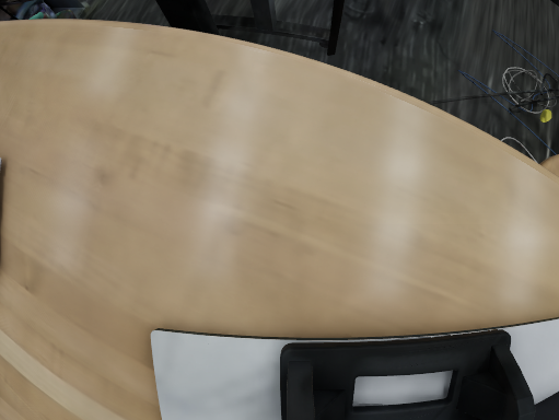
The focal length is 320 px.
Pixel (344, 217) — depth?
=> Approx. 16.3 cm
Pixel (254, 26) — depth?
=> Approx. 115.3 cm
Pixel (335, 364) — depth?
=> Approx. 14.3 cm
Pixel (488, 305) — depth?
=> Approx. 15.2 cm
